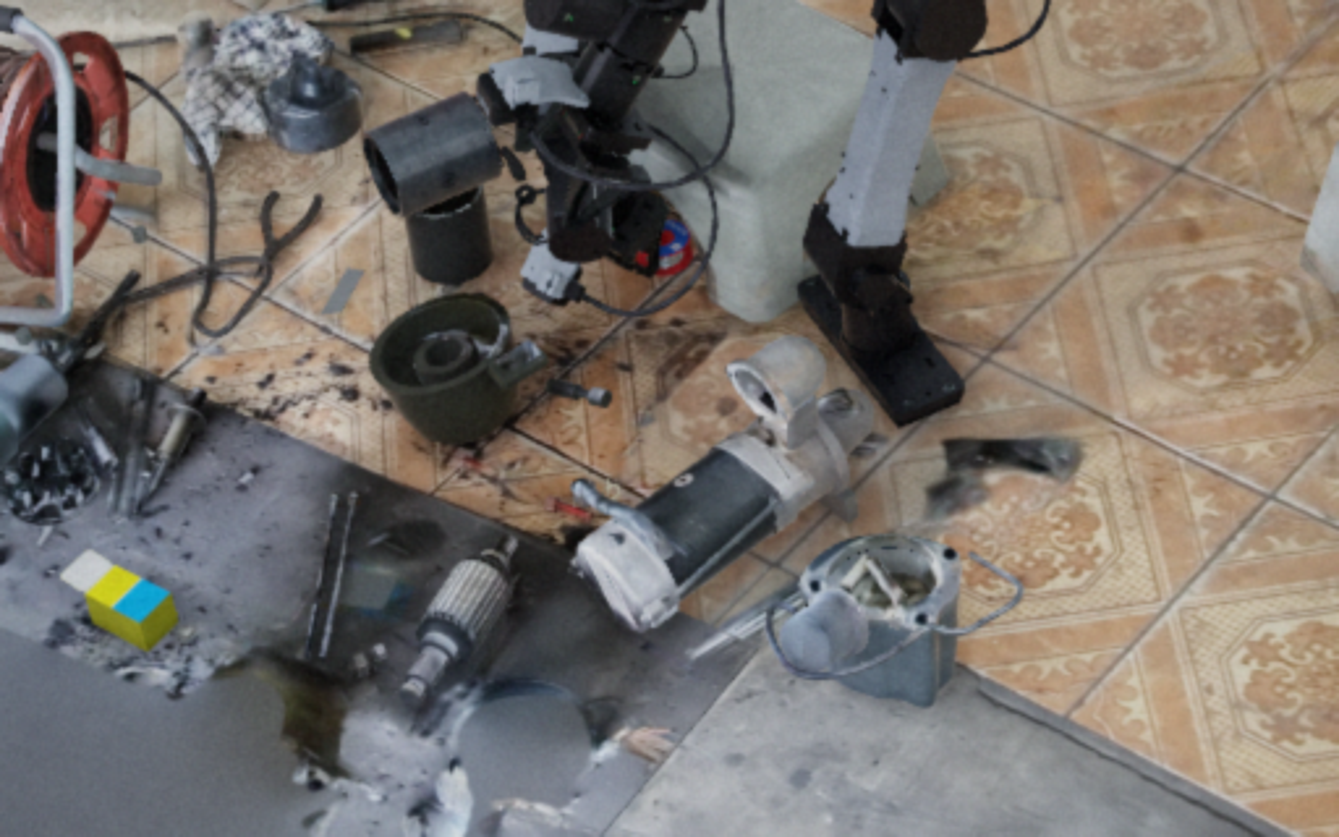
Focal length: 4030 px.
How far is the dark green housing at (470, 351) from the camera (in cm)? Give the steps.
Real span ≈ 12.8 cm
Endpoints: (400, 414), (509, 317)
Span in the image = √((509 − 400)² + (414 − 317)²) = 146 px
Depth = focal length × real span / span in the image = 4030 × 12.8 / 146 = 353.3 cm
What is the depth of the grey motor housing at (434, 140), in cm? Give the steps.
Real span ≈ 8.5 cm
Endpoints: (421, 107), (457, 194)
Span in the image = √((457 − 421)² + (194 − 107)²) = 94 px
Depth = focal length × real span / span in the image = 4030 × 8.5 / 94 = 364.4 cm
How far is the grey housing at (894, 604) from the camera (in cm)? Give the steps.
Real span ≈ 13.5 cm
Endpoints: (871, 695), (912, 536)
Span in the image = √((912 − 871)² + (695 − 536)²) = 164 px
Depth = focal length × real span / span in the image = 4030 × 13.5 / 164 = 331.7 cm
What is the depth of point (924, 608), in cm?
325.2
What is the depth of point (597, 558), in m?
3.346
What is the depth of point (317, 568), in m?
3.482
